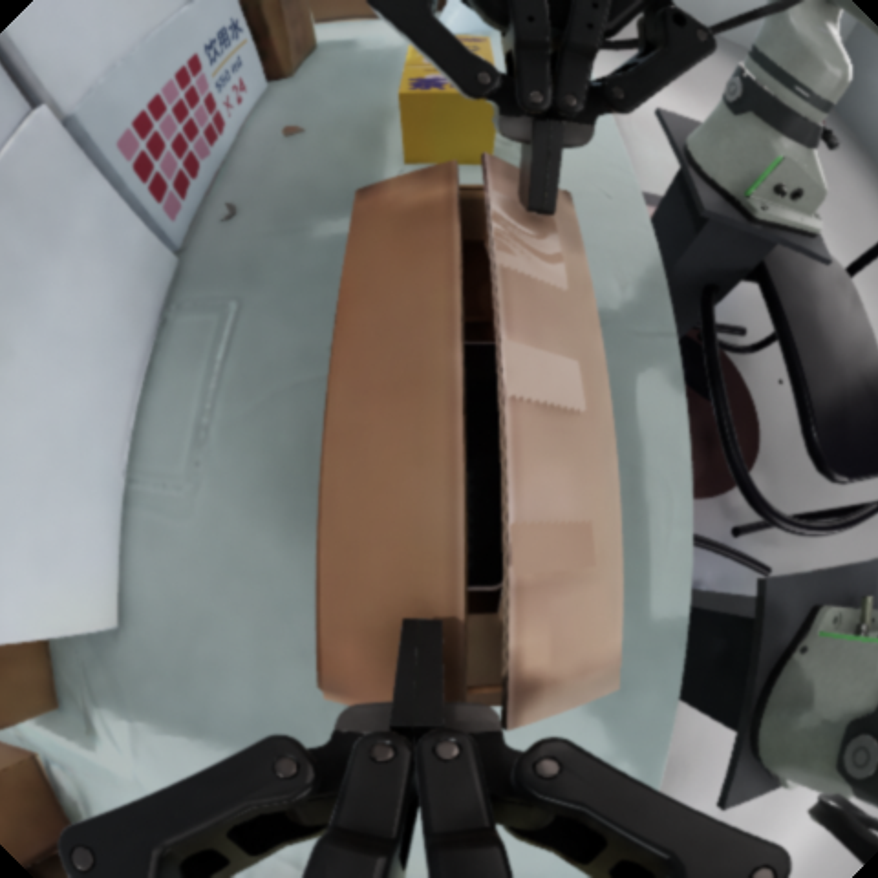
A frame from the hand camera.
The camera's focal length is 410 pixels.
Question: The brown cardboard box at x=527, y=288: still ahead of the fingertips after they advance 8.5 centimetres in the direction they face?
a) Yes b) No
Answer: b

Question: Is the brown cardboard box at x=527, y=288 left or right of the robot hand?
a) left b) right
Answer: b

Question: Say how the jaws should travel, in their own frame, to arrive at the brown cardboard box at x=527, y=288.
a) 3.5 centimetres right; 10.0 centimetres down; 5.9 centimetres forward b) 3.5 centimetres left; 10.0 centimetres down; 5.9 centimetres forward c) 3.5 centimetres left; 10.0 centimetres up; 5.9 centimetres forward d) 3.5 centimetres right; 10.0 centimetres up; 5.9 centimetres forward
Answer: d

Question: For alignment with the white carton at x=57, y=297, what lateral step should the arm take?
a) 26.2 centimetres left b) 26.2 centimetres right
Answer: a

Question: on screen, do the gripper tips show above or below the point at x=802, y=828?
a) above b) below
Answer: a

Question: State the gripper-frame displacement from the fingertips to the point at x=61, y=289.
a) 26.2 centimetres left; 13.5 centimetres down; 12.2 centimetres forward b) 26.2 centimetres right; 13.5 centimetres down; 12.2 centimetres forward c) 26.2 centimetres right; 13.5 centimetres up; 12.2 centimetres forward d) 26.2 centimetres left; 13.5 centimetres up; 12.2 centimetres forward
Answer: d

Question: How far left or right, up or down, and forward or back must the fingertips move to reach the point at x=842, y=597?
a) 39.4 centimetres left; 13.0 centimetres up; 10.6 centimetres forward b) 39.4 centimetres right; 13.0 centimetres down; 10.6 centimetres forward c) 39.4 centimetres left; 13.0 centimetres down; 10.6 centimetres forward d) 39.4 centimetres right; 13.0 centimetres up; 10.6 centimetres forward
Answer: b

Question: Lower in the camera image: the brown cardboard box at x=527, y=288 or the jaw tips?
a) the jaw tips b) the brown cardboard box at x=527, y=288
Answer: a

